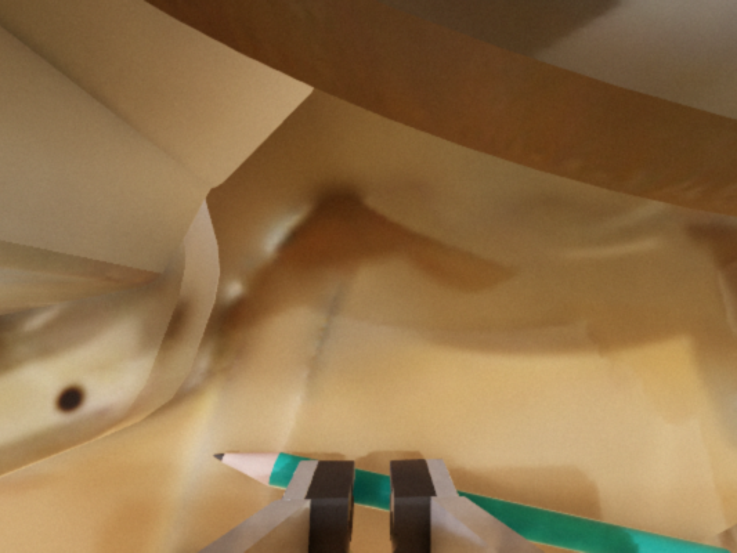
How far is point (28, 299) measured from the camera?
0.07m

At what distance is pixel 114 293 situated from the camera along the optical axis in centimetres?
7.6

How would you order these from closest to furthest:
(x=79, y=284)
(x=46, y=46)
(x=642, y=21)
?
1. (x=642, y=21)
2. (x=46, y=46)
3. (x=79, y=284)

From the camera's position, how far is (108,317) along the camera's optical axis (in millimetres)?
75

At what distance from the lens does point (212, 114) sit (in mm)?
65

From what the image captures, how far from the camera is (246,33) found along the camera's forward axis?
2.9cm

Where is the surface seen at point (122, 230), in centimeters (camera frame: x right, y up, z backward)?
(-5.0, 1.0, -6.2)

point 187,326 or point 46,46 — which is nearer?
point 46,46

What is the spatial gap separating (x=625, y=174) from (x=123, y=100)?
0.250 feet

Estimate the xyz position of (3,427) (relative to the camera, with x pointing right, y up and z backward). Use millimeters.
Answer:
(-84, -35, -73)

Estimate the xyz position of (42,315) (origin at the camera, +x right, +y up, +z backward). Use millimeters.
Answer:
(-80, -10, -76)

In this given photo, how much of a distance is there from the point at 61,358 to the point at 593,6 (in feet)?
0.37

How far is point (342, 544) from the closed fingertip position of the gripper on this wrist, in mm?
19

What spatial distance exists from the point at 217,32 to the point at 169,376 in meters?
0.08

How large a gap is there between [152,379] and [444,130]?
3.51 inches

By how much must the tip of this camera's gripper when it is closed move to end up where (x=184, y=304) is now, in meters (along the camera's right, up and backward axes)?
(-0.051, 0.051, -0.003)

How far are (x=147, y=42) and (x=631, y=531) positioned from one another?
163 mm

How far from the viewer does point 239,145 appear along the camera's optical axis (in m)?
0.08

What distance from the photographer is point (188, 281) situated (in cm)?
8.0

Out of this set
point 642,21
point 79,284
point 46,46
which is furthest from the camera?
point 79,284

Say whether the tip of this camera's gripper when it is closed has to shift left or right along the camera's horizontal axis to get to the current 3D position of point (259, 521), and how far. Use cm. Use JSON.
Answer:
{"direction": "left", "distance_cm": 2.2}

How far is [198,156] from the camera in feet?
0.23

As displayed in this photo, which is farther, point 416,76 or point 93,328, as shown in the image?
point 93,328

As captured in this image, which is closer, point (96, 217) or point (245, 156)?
point (96, 217)

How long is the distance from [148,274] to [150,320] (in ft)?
0.04

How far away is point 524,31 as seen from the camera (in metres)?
0.02
